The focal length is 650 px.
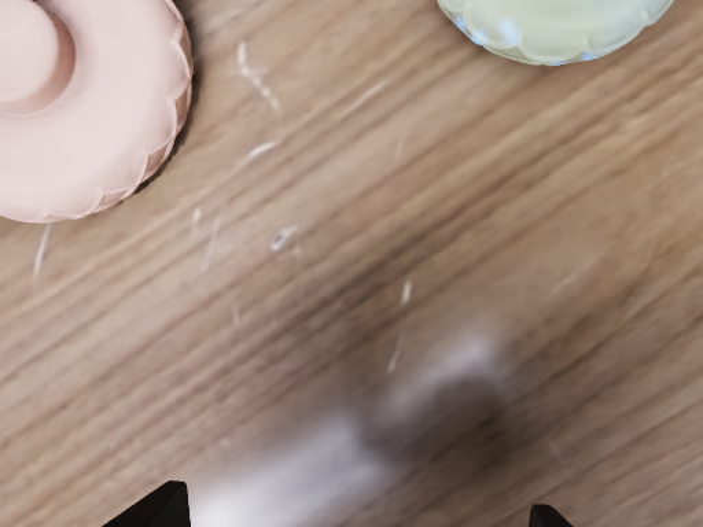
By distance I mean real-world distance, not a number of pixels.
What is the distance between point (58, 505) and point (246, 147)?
10.6 centimetres

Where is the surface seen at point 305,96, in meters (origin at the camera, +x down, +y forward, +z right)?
(-0.044, 0.170, -0.012)

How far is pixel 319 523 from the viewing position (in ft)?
0.541

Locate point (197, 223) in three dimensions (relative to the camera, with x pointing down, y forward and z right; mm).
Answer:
(-11, 170, -41)

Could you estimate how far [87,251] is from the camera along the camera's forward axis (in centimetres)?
17.2

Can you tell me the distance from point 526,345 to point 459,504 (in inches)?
1.72

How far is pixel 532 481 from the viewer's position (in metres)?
0.162

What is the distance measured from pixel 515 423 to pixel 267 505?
67 millimetres

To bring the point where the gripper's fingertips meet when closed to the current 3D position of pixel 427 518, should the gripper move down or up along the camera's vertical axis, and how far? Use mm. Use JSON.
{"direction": "down", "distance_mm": 22}

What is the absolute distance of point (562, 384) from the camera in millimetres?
163

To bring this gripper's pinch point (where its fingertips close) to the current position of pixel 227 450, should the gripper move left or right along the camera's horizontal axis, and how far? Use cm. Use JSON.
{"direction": "left", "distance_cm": 3.3}

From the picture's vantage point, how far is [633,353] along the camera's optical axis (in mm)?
162

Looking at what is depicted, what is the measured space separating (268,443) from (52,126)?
9.5 cm

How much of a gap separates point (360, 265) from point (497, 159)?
4.5cm

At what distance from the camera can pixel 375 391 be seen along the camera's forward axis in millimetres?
166

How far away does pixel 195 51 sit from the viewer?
0.566 ft

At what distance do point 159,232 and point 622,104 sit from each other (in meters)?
0.124

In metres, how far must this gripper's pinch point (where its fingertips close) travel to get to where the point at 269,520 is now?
0.068

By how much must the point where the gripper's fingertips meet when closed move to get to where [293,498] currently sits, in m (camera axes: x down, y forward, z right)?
(0.018, 0.060, -0.016)

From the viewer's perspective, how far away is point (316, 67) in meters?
0.170

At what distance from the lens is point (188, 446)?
168 mm

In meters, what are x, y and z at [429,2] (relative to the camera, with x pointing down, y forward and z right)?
(-0.069, 0.170, 0.020)
